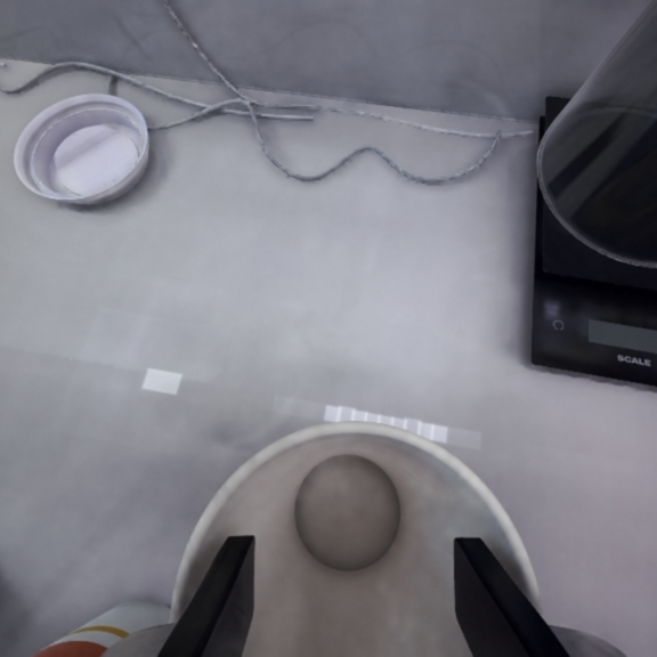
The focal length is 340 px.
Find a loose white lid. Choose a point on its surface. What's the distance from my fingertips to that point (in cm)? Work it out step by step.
Where the fingertips would meet: at (354, 565), depth ≈ 9.4 cm
Loose white lid: at (64, 144), depth ≈ 25.4 cm
Ahead = object depth - fingertip depth = 25.4 - 9.4 = 16.0 cm
Right of the fingertips ≈ -20.9 cm
Down from the fingertips ≈ -20.5 cm
Distance = √(ahead² + right² + down²) = √(16.0² + (-20.9)² + (-20.5)²) = 33.4 cm
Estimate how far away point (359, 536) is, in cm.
18.0
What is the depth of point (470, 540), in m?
0.088
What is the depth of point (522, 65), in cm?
22.5
